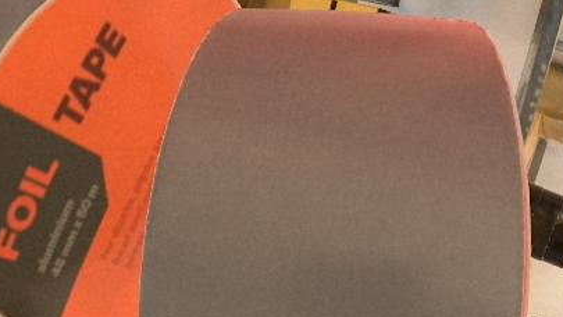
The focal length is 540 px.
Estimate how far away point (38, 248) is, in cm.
13.2
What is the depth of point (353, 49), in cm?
8.3
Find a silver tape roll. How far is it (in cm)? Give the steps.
Position in the image: (385, 198)
Opposite edges: (140, 271), (528, 297)
Apparent size = sqrt((528 - 140)**2 + (297 - 271)**2) = 389 px
Real size ~ 5.1 cm
Depth = focal length * real size / apparent size = 540 * 5.1 / 389 = 7.1 cm
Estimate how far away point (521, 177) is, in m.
0.071
